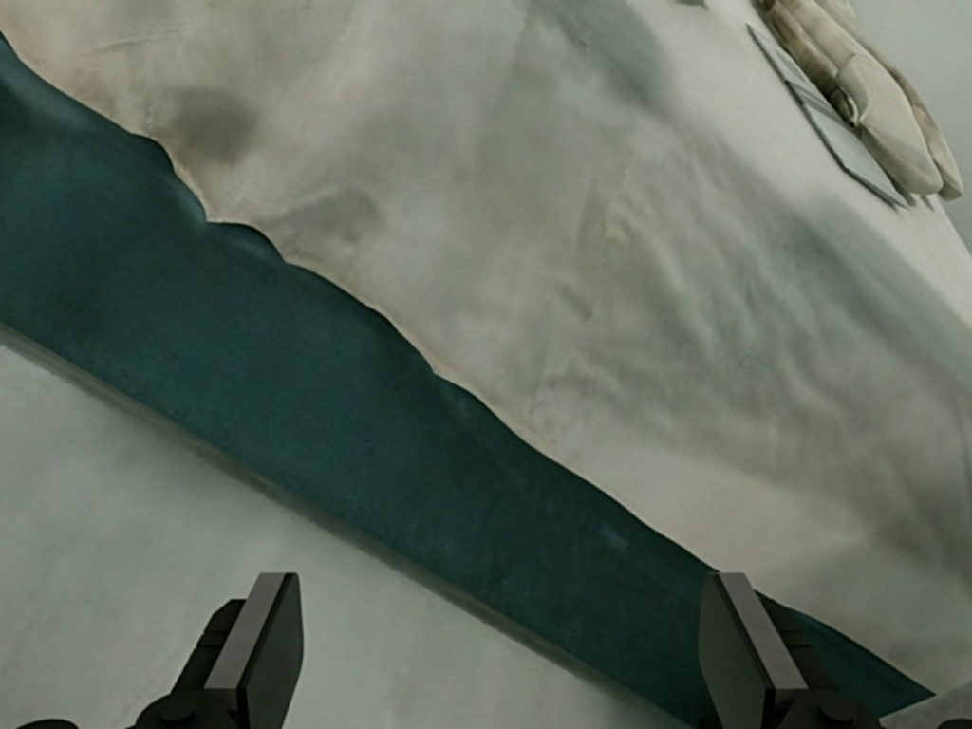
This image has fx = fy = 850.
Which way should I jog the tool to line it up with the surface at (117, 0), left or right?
From what I can see, left.

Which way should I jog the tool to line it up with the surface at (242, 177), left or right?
From what I can see, left.

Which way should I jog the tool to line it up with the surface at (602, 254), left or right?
From what I can see, right.

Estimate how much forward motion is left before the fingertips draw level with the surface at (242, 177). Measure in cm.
Still 37.2 cm.

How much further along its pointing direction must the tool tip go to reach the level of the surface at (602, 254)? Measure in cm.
That'd be 36.8 cm.

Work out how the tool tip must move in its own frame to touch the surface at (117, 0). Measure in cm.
It's 21.0 cm to the left, 15.2 cm up and 36.3 cm forward in the gripper's frame.

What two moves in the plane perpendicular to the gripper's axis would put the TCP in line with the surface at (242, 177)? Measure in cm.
In the gripper frame, pointing the fingers straight at the surface at (242, 177) calls for a shift of 15.0 cm to the left and 5.4 cm up.

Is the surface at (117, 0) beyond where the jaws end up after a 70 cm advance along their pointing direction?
no

